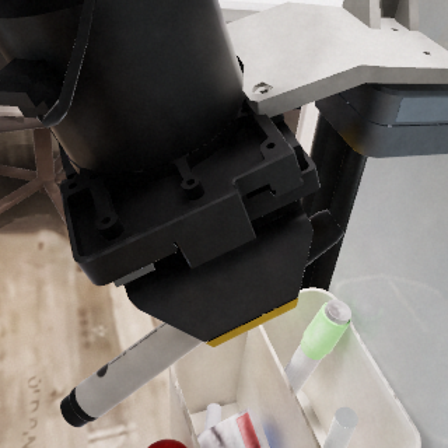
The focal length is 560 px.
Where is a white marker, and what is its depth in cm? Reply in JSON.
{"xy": [116, 380], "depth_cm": 23.1}
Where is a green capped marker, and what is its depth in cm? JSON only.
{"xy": [301, 366], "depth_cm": 35.2}
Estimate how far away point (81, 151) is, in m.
0.15
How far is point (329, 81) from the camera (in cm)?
15.5
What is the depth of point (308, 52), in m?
0.16
